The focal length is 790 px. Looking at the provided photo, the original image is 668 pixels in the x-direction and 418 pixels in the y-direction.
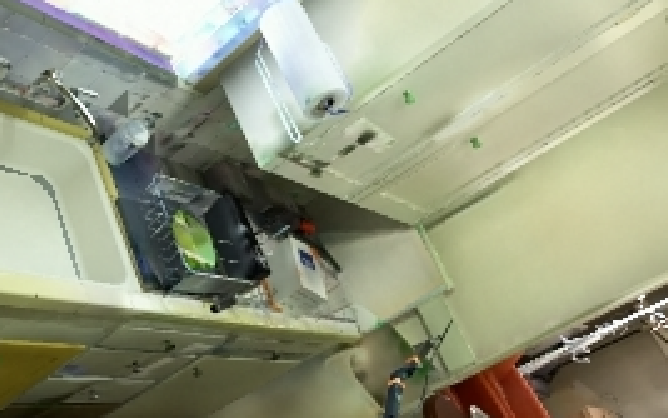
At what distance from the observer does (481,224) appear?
2.83m

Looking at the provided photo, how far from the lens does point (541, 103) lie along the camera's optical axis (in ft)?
8.03

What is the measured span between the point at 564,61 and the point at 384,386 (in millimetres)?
1244

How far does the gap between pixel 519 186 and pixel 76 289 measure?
1.60 meters

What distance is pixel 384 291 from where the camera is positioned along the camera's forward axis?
291.8cm

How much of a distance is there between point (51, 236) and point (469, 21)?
114.0 centimetres

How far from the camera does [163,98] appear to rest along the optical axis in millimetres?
2159

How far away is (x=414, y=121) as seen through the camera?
2.21m

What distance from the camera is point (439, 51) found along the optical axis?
1.94m

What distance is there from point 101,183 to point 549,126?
136.6 cm

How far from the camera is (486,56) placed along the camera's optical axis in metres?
2.07

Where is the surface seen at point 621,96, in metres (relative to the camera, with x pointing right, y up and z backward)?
(0.811, 0.323, -2.615)

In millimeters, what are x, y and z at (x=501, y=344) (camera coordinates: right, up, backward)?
(518, -440, -2718)

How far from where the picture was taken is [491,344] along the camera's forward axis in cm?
273.3

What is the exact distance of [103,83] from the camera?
1989 millimetres

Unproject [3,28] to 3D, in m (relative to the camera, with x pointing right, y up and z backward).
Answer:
(-0.729, 0.406, -1.676)
